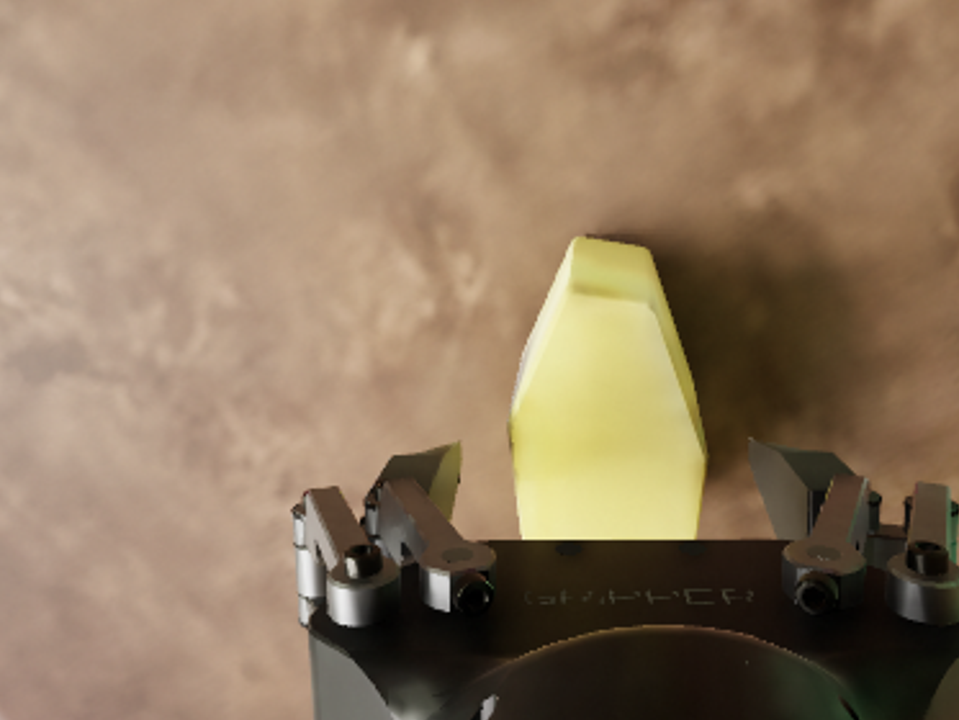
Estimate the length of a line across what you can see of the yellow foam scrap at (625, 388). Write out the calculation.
Physical span ≈ 4.7 cm
Endpoints: (514, 388), (693, 388)
Span in pixels = 693 - 514 = 179 px
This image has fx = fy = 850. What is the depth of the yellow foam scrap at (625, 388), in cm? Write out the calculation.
Depth = focal length · physical span / span in pixels = 850 · 4.7 / 179 = 22.3 cm
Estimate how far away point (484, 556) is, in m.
0.121
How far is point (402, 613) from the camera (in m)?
0.118
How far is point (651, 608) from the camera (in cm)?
11.8
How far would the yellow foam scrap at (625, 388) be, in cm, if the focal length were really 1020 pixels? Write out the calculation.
Depth = focal length · physical span / span in pixels = 1020 · 4.7 / 179 = 26.8 cm
